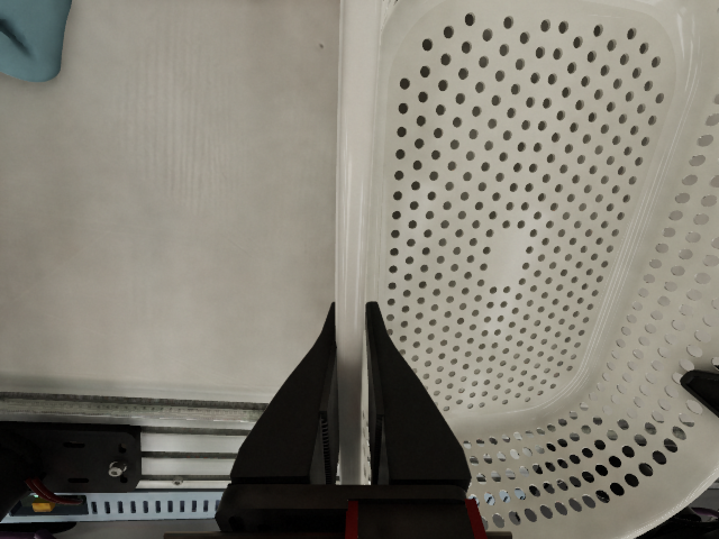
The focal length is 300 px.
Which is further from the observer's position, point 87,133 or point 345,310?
point 87,133

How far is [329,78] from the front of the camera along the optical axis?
17.8 centimetres

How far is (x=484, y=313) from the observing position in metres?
0.22

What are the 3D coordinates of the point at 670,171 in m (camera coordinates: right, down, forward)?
(0.202, -0.064, 0.195)

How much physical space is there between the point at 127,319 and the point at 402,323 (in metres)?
0.21

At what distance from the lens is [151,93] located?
0.554ft

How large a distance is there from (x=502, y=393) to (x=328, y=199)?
0.708ft

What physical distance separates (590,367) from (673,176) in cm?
15.6

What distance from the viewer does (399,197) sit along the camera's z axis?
21.0 cm

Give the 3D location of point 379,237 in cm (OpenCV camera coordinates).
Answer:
(1.2, -2.0, 18.8)

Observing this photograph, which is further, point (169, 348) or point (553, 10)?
point (169, 348)

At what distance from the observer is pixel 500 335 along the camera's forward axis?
0.23m

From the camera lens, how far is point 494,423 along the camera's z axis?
0.26 meters

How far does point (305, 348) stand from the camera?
0.808 feet

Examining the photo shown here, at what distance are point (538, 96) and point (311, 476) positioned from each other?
213 millimetres

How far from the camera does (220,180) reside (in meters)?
0.19

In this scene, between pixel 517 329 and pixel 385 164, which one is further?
pixel 517 329
